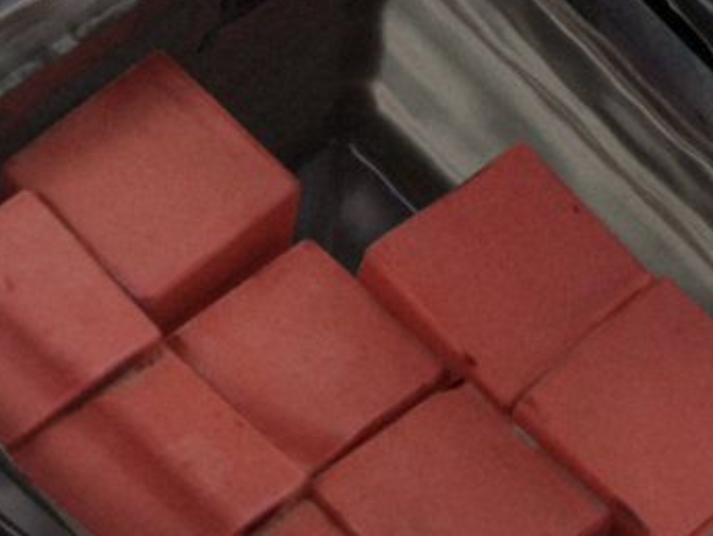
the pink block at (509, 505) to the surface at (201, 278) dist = 16 centimeters
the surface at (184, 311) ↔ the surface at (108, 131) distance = 8 centimeters
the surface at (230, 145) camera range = 181 centimeters
